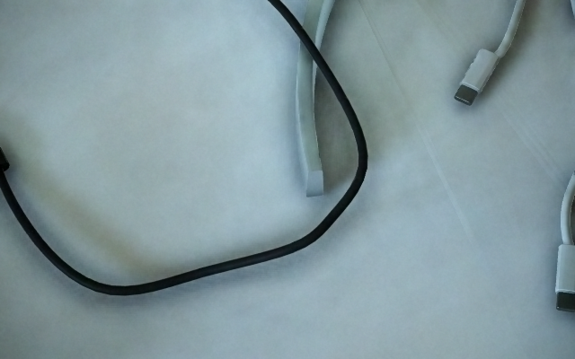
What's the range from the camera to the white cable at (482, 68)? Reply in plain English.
It's roughly 21.1 in from the lens.

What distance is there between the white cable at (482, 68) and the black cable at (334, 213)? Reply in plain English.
4.0 in

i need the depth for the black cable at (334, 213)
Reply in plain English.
The depth is 19.1 in.

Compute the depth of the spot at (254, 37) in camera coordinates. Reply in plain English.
The spot at (254, 37) sits about 21.7 in away.

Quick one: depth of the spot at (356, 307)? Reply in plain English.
Looks like 19.2 in.

